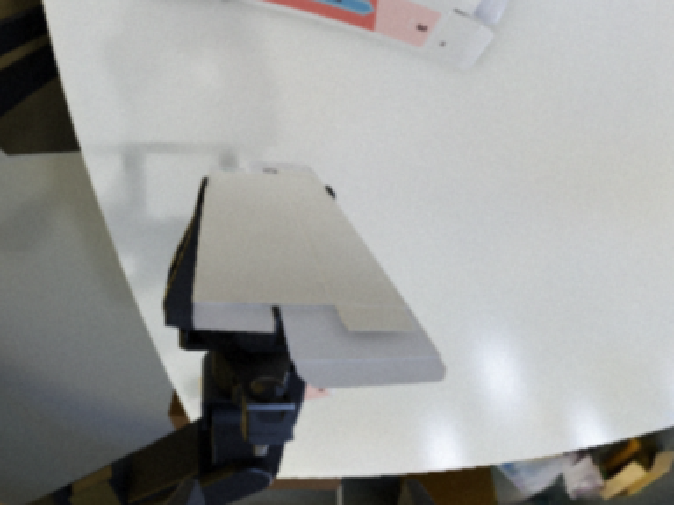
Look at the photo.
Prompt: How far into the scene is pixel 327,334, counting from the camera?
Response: ~0.137 m

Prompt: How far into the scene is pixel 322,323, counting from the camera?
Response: ~0.142 m

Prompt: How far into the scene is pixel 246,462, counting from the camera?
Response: ~0.331 m

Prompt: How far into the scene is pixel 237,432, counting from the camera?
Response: ~0.312 m

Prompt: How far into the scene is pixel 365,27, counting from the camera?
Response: ~0.309 m

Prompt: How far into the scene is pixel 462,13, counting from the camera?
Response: ~0.293 m

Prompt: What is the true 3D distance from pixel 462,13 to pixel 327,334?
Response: ~0.274 m

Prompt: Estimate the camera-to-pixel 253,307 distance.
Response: ~0.143 m

